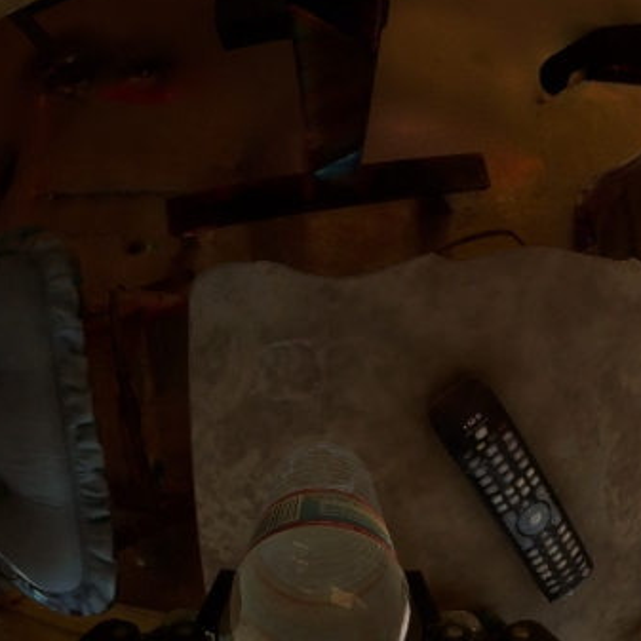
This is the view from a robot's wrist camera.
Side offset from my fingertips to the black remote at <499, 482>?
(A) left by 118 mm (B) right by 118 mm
(B) right by 118 mm
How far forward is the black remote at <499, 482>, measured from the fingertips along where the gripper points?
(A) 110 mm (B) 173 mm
(A) 110 mm
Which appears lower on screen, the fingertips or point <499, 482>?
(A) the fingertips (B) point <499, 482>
(A) the fingertips
